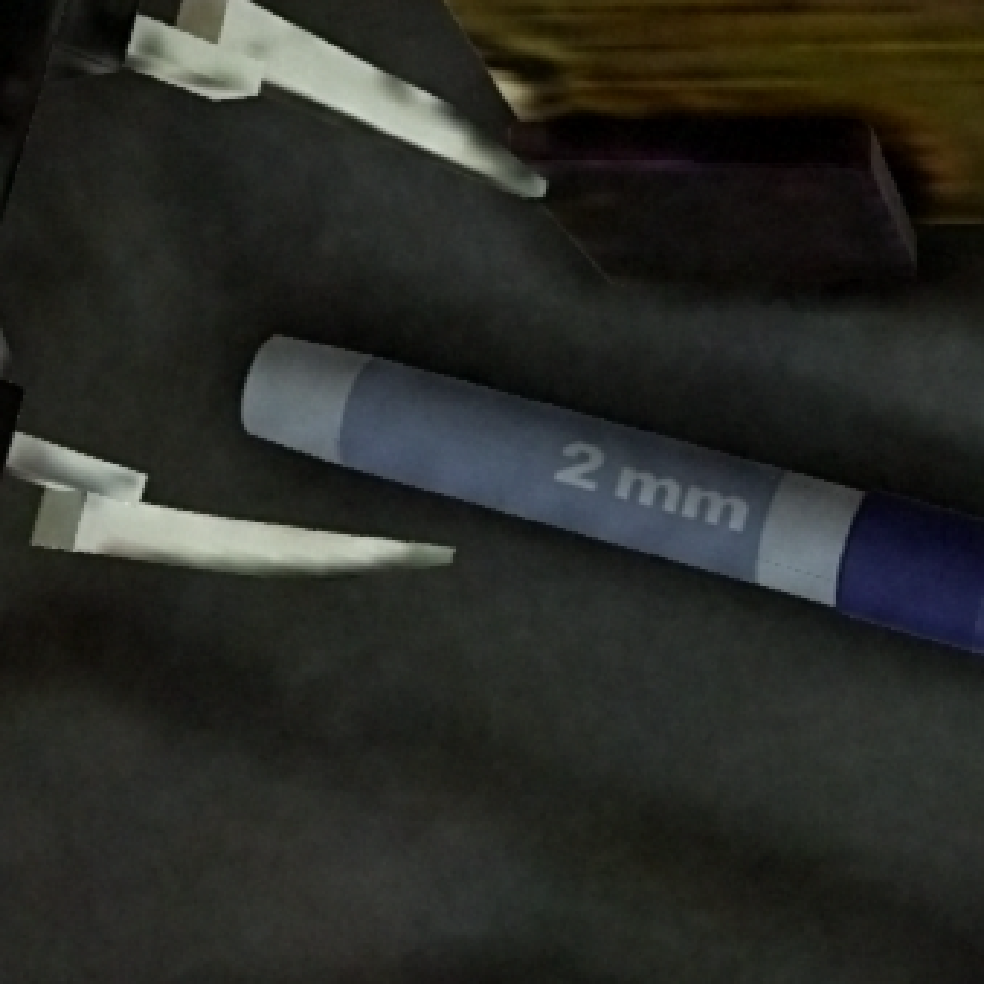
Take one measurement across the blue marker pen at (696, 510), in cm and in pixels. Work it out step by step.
Actual size ≈ 1.6 cm
Opposite edges: (682, 563), (714, 449)
Apparent size = √((714 - 682)² + (563 - 449)²) = 118 px
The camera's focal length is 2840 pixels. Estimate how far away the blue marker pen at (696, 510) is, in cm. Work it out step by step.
Depth = focal length · actual size / apparent size = 2840 · 1.6 / 118 = 38.5 cm
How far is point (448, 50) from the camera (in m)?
0.411
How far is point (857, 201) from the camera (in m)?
0.379
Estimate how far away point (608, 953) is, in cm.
38.3
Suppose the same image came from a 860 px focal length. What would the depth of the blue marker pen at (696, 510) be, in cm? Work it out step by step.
Depth = focal length · actual size / apparent size = 860 · 1.6 / 118 = 11.7 cm
